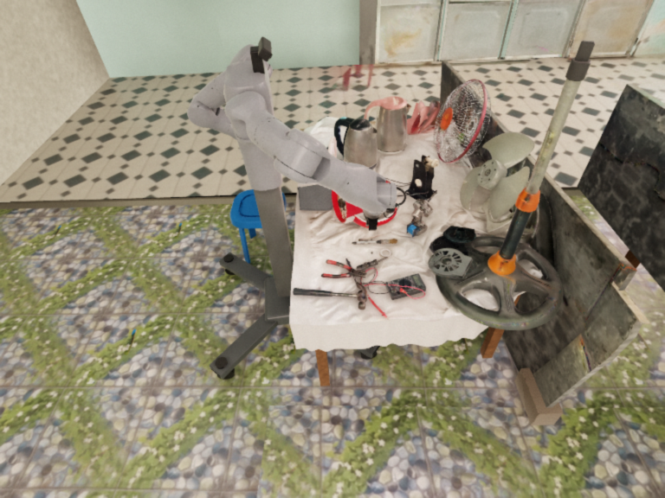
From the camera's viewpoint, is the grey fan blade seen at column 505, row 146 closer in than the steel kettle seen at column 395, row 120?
yes
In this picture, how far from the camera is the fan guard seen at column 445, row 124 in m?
Roughly 1.87 m.
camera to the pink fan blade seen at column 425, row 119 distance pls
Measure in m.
2.19 m or so.
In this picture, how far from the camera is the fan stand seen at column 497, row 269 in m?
Close to 1.36 m.
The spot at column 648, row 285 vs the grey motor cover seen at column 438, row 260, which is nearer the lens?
The nearer one is the grey motor cover seen at column 438, row 260.
